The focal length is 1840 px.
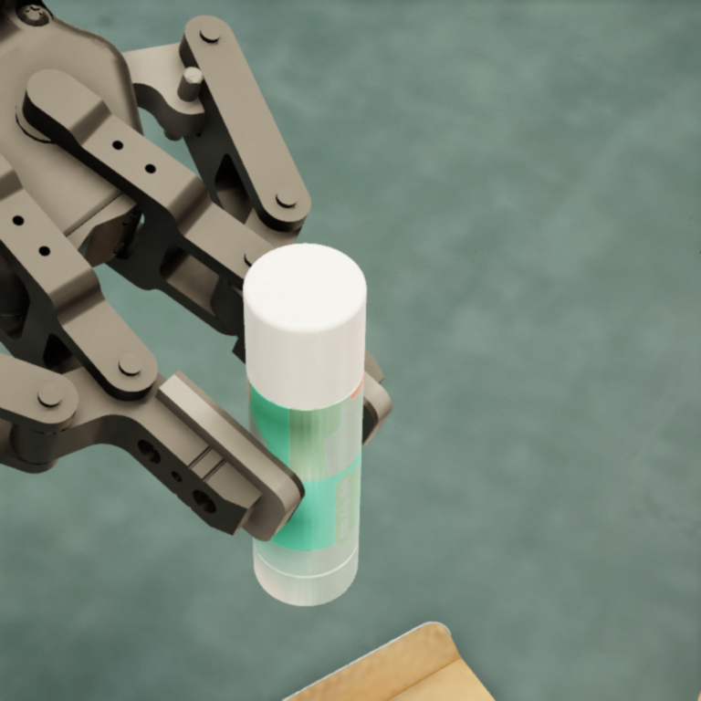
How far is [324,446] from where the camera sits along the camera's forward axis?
38.4 cm

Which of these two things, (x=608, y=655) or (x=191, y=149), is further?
(x=608, y=655)

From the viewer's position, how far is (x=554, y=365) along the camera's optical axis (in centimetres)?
71.9

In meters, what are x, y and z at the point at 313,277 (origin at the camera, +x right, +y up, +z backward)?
(-0.007, 0.014, -0.366)

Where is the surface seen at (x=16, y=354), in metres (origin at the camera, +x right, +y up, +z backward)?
(-0.074, -0.001, -0.411)

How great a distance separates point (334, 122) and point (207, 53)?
0.385 m

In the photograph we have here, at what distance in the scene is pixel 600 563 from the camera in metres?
0.654

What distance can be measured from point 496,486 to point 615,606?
66 millimetres

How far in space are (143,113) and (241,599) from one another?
10.48 inches

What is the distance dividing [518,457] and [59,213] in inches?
12.59

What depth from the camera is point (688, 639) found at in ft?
2.077

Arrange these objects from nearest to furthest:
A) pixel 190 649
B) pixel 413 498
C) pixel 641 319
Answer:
1. pixel 190 649
2. pixel 413 498
3. pixel 641 319

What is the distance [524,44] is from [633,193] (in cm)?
11.0

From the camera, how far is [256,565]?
427mm

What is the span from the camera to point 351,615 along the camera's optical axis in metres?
0.637

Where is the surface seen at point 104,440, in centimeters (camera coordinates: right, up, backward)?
(-5.3, -1.9, -39.6)

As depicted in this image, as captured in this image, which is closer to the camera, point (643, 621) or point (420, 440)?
point (643, 621)

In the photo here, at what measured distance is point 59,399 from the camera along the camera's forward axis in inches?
14.83

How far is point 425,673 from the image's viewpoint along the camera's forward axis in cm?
61.5

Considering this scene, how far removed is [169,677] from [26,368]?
26.2 centimetres

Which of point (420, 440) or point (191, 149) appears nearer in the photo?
point (191, 149)

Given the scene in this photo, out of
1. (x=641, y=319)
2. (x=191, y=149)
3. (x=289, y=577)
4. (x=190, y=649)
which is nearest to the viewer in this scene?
(x=289, y=577)

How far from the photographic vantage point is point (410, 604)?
641mm
